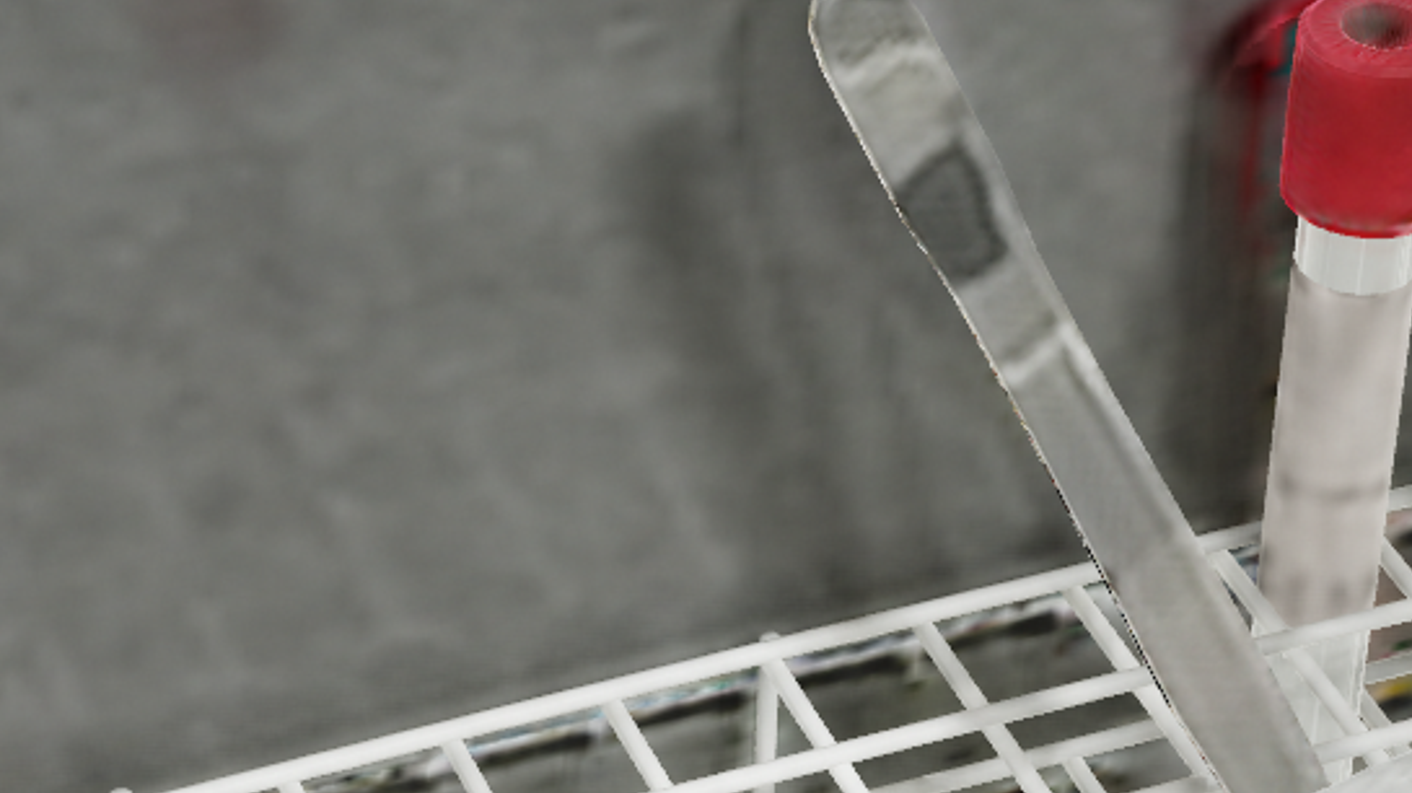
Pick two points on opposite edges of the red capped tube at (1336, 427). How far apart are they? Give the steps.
Physical size ≈ 1.2 cm
Opposite edges: (1275, 420), (1396, 435)
Size in the image = sqrt((1396 - 1275)^2 + (435 - 420)^2) = 122 px
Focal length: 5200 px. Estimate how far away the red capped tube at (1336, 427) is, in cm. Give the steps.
Depth = focal length * physical size / size in the image = 5200 * 1.2 / 122 = 51.1 cm
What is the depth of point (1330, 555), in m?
0.530
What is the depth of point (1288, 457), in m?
0.526
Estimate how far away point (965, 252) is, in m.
0.463
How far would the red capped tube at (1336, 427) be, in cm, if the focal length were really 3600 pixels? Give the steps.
Depth = focal length * physical size / size in the image = 3600 * 1.2 / 122 = 35.4 cm
